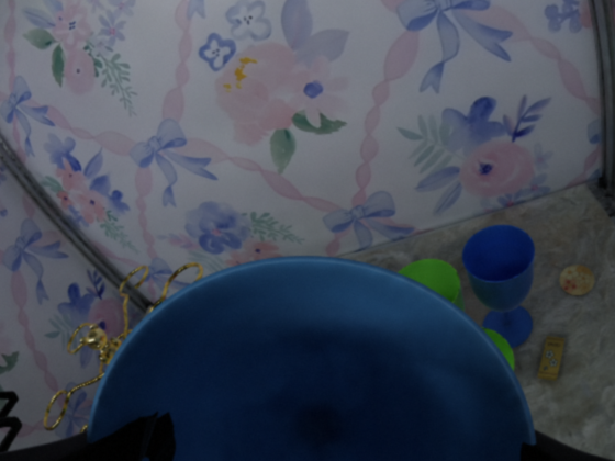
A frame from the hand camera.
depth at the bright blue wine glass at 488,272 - 414 millimetres
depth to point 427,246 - 630 millimetres
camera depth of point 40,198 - 721 millimetres
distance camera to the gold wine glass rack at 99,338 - 298 millimetres
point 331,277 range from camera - 69 millimetres
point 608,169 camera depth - 492 millimetres
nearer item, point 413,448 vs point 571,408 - point 413,448
